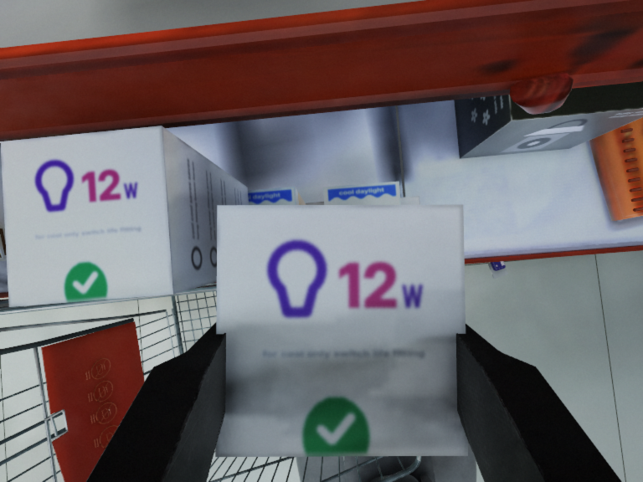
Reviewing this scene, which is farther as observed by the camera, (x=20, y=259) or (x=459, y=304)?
(x=20, y=259)

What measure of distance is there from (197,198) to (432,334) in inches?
4.61

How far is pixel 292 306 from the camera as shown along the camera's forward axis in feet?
0.258

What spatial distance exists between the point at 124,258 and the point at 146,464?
0.086 meters

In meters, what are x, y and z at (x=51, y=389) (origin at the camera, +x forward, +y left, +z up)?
(0.489, 0.439, -0.242)

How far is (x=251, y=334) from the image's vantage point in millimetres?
78

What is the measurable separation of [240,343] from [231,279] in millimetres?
17

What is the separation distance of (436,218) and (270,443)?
7.3cm

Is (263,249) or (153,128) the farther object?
(153,128)

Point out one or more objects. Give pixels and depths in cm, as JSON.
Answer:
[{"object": "wire shopping cart", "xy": [100, 378], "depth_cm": 54.9}, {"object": "white box", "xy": [376, 353], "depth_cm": 7.8}]

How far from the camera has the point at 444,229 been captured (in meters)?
0.079

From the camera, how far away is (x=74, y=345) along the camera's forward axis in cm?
52.8

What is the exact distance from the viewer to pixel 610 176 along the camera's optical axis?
414 mm

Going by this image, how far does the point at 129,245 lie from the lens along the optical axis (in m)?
0.115

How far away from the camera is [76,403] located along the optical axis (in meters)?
0.514

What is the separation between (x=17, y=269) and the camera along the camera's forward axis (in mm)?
117

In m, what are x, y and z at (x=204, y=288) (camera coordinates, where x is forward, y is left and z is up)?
(0.415, 0.161, -0.065)

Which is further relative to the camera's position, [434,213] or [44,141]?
[44,141]
